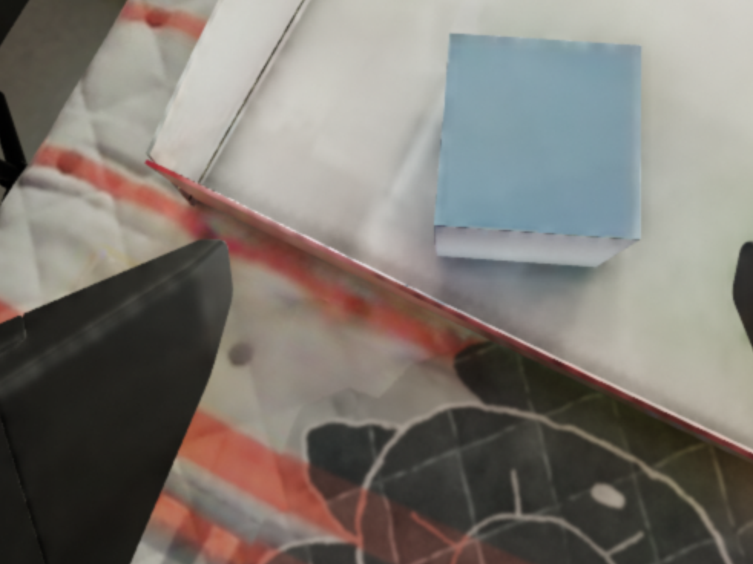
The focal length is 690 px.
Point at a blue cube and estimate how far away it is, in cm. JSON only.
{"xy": [577, 138], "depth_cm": 20.3}
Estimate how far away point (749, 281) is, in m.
0.106
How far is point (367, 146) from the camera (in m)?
0.265
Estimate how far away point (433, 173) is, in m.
0.262
